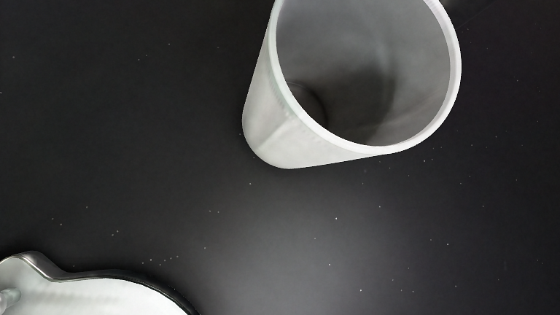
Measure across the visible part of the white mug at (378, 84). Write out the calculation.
True size ≈ 9.1 cm
Edges: (250, 84), (459, 84)
Apparent size = 459 − 250 = 209 px
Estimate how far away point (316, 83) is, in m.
0.240
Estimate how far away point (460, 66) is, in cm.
13.7
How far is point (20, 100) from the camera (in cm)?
20.6
